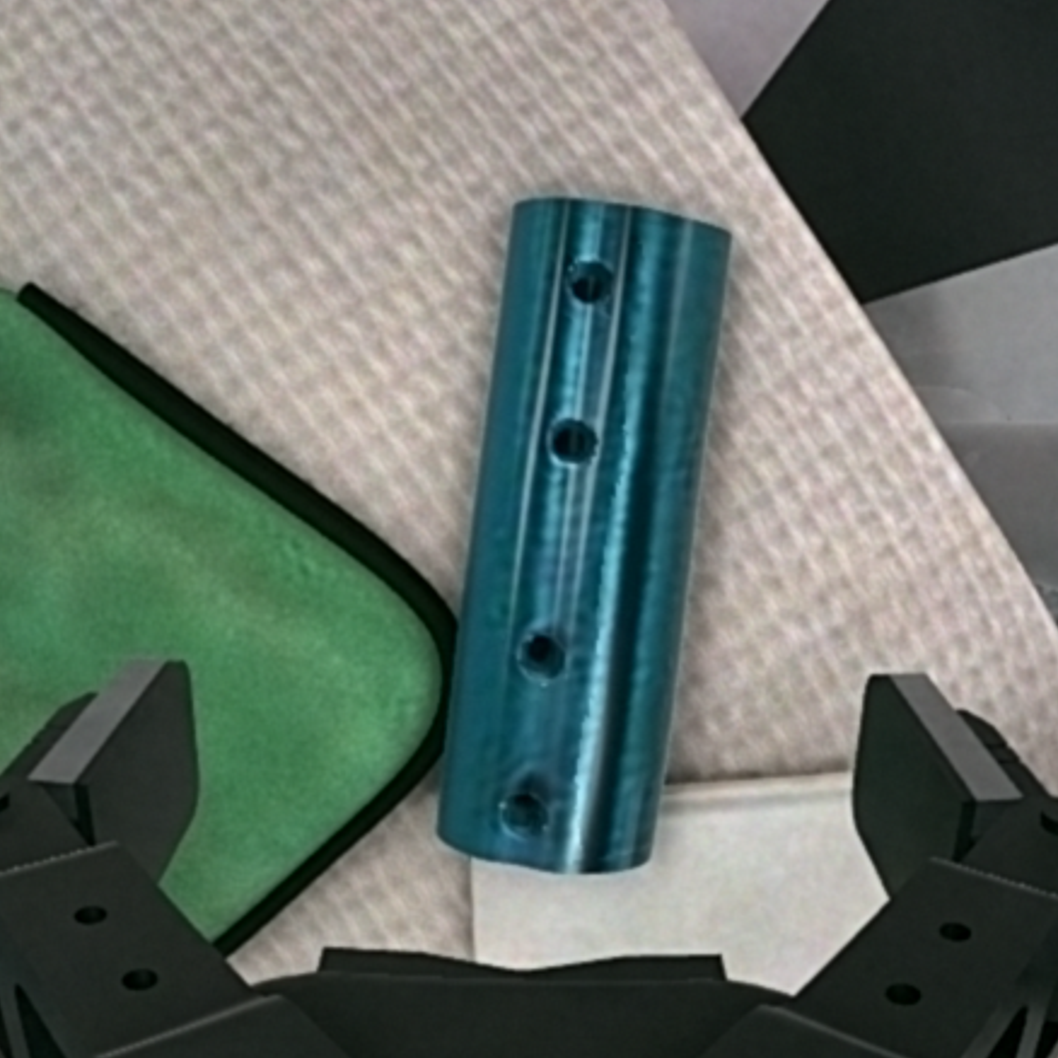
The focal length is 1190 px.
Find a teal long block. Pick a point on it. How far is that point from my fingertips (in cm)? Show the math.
Where the fingertips would meet: pixel (526, 722), depth ≈ 15.2 cm
Teal long block: pixel (578, 419), depth ≈ 29.6 cm
Ahead = object depth − fingertip depth = 29.6 − 15.2 = 14.4 cm
Right of the fingertips ≈ 1.2 cm
Down from the fingertips ≈ -4.4 cm
Straight-line distance = √(ahead² + right² + down²) = √(14.4² + 1.2² + (-4.4)²) = 15.1 cm
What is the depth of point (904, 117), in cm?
49.9
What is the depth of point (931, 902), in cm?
8.1
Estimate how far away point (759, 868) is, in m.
0.318
